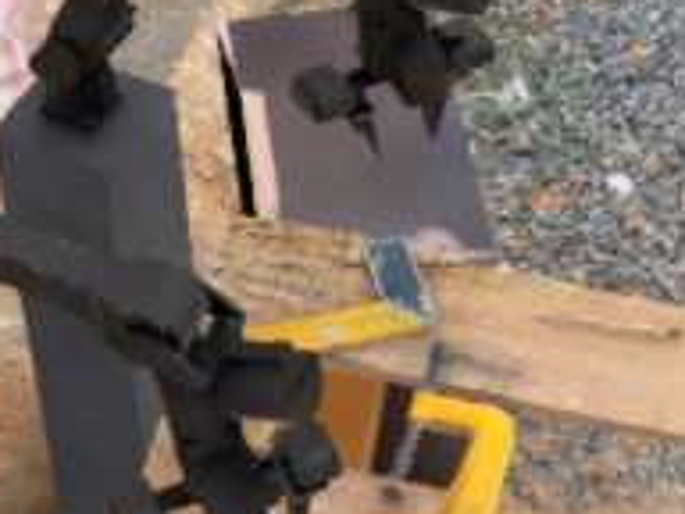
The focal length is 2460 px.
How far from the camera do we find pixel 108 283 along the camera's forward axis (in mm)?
1853

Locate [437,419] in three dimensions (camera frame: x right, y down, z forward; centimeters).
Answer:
(8.6, 14.7, 223.1)

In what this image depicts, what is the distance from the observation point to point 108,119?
254.4 centimetres

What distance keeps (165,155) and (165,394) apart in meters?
0.747

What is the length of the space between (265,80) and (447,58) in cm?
88.9

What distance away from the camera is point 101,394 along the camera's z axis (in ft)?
9.082

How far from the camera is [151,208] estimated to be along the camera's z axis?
2.615m

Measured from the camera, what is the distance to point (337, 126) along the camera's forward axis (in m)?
2.985

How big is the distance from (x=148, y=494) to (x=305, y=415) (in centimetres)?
15.9

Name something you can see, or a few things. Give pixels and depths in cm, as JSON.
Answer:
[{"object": "yellow clamp", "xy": [479, 426], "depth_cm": 222.3}]

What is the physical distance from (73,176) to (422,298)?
416 millimetres

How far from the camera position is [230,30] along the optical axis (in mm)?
3148

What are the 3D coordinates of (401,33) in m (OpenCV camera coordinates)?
(0.052, -0.198, 2.204)

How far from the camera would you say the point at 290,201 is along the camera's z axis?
114.34 inches

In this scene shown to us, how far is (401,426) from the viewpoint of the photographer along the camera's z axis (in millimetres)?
3061
